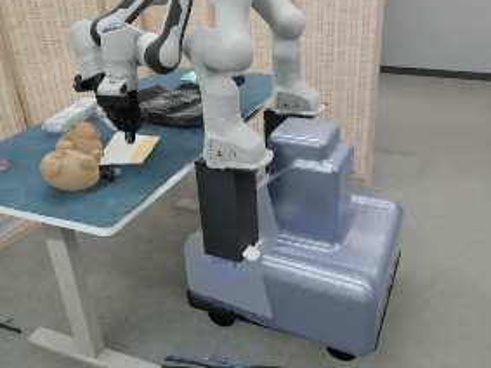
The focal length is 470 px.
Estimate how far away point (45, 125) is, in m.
1.695
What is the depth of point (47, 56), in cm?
222.6
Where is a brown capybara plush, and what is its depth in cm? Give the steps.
Pixel: (73, 169)
Edges: (57, 140), (98, 177)
Apparent span = sqrt((98 - 57)^2 + (177 - 140)^2) = 55 px
True span ≈ 15.6 cm
Depth = focal length * true span / apparent span = 470 * 15.6 / 55 = 133.3 cm
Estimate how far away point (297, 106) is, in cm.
182.8
